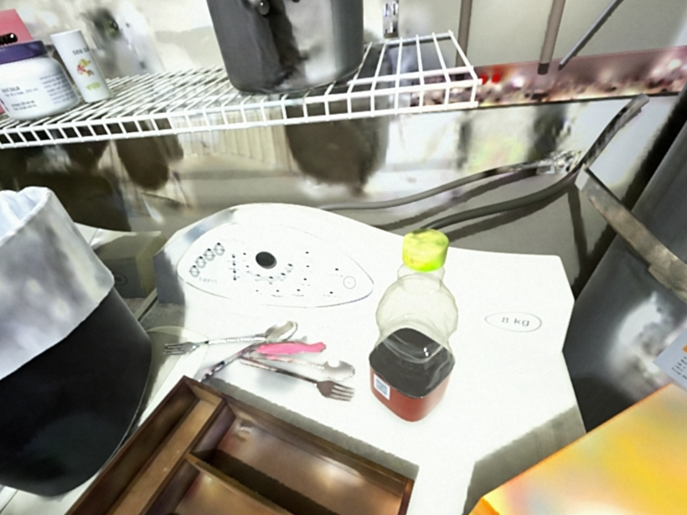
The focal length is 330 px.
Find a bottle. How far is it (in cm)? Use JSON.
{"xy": [409, 319], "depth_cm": 29.5}
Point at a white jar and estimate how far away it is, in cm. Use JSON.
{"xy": [30, 78], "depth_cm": 45.5}
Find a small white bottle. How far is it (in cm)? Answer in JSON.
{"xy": [84, 68], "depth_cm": 48.8}
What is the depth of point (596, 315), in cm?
55.1
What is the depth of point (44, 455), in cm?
33.2
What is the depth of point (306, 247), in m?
0.505
